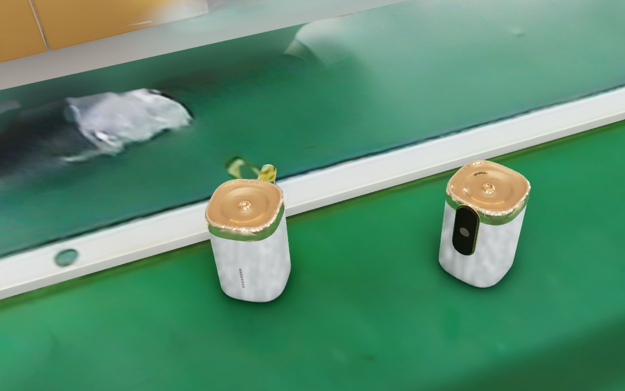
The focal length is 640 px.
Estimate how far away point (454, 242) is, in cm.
44.2
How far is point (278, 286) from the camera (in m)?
0.454
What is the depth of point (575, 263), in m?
0.472
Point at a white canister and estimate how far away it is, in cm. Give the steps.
Pixel: (250, 242)
Edges: (241, 179), (253, 301)
Apparent size = √((253 - 241)² + (301 - 179)²) = 123 px
True size ≈ 8.7 cm
Depth = focal length × true size / apparent size = 640 × 8.7 / 123 = 45.3 cm
